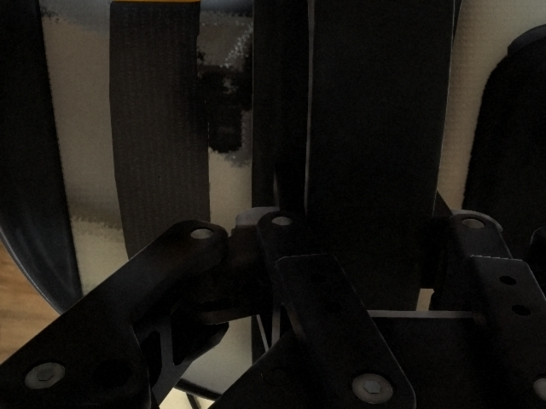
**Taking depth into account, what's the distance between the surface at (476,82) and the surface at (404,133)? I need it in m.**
0.062 meters

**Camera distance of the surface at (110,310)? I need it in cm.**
9.5 centimeters

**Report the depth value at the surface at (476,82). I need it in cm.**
17.4 centimeters

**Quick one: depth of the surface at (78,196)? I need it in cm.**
18.8 centimeters

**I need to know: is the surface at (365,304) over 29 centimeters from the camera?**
Nope

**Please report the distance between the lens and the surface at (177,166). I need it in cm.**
18.1 centimeters

